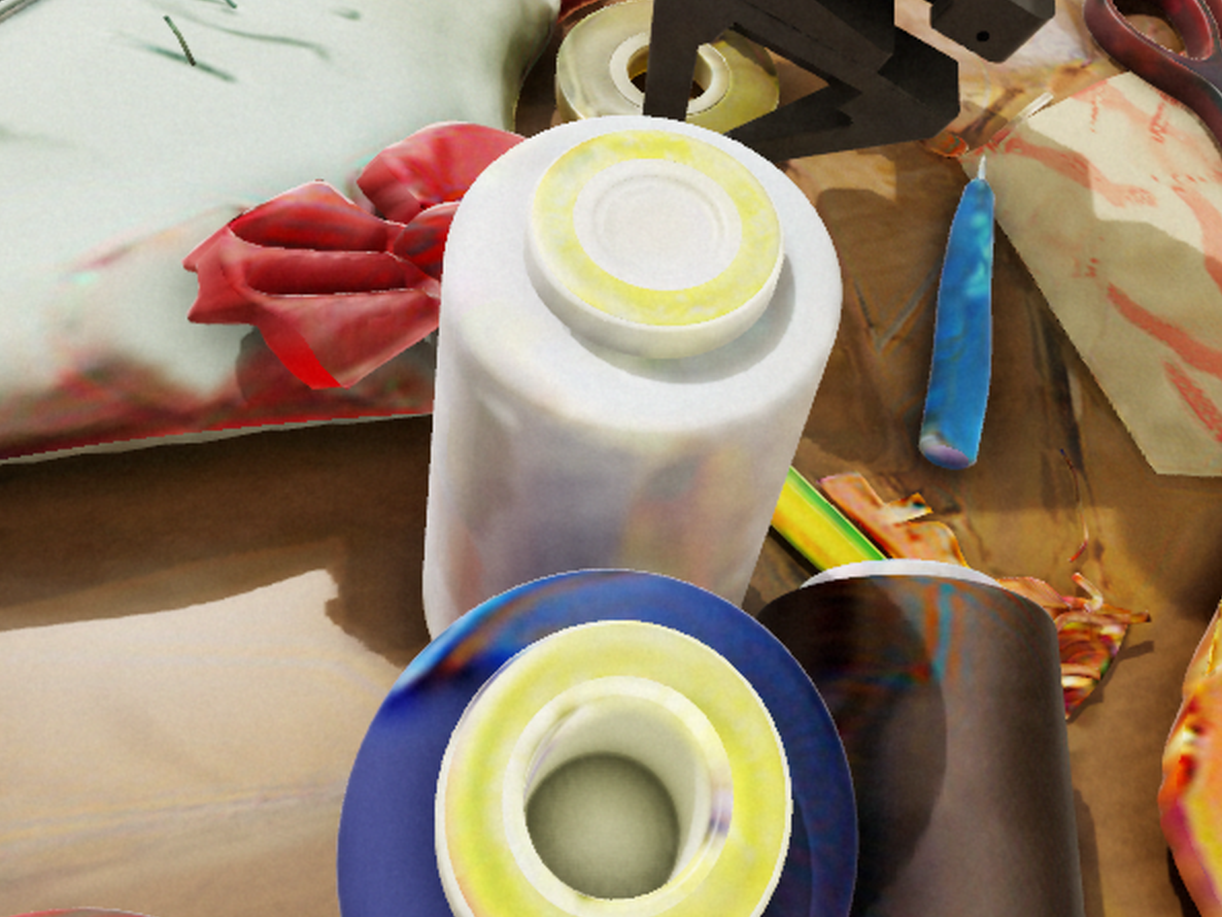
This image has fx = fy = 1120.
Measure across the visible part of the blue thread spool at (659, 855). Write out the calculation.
True size: about 4.5 cm
Endpoints: (335, 855), (857, 855)
Size in the image = 857 - 335 = 522 px
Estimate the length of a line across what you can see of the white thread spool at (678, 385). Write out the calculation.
True size: about 4.5 cm
Endpoints: (437, 370), (815, 395)
Size in the image = sqrt((815 - 437)^2 + (395 - 370)^2) = 379 px
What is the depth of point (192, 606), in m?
0.203
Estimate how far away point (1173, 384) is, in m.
0.274
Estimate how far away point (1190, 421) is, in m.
0.268
